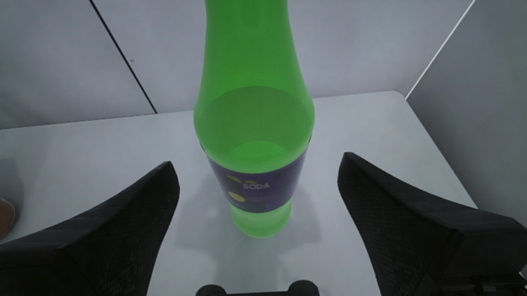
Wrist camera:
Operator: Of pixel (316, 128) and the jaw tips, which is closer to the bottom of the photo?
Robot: the jaw tips
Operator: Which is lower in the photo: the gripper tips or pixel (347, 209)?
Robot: pixel (347, 209)
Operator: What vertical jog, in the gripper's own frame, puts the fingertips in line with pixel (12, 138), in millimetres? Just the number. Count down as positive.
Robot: 70
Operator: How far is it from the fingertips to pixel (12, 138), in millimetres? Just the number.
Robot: 403
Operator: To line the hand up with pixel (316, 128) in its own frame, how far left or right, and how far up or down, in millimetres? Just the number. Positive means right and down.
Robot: (84, 59)
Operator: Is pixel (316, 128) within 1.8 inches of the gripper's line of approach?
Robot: no
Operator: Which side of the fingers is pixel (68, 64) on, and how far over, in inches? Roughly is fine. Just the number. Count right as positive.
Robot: -9
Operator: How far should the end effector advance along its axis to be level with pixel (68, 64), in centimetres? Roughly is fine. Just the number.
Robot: 18
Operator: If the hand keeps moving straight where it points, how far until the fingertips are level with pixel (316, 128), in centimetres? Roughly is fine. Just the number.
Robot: 19
